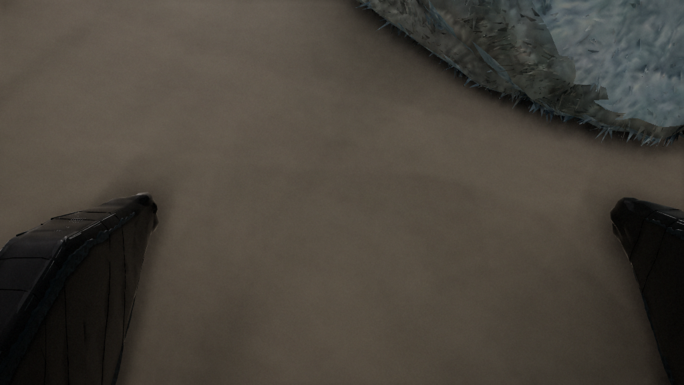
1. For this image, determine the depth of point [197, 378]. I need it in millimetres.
100 millimetres.
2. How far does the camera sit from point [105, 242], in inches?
3.4 inches.
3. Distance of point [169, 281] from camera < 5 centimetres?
No.
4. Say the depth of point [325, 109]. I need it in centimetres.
13.7 centimetres.
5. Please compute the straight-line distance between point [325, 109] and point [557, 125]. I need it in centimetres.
5.0 centimetres.
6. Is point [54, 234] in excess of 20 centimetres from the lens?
No.
